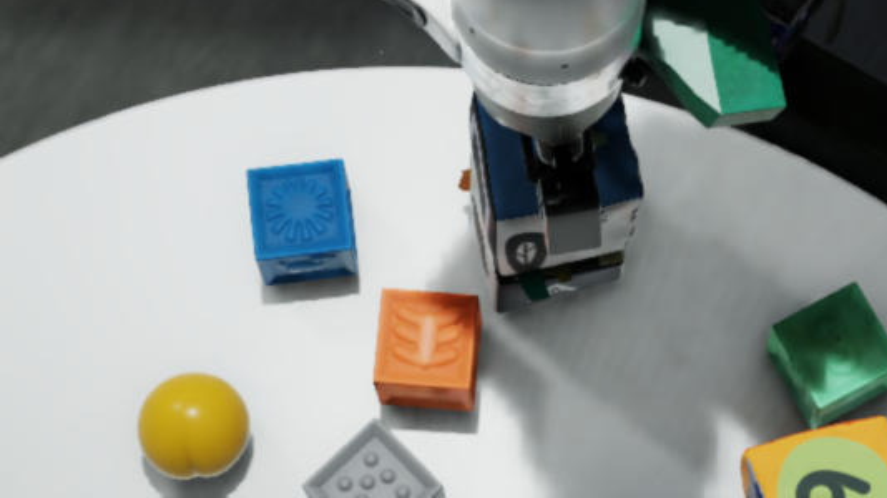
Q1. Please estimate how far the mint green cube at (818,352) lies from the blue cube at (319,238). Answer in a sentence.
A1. My estimate is 1 foot.

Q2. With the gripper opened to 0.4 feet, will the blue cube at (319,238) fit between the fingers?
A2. yes

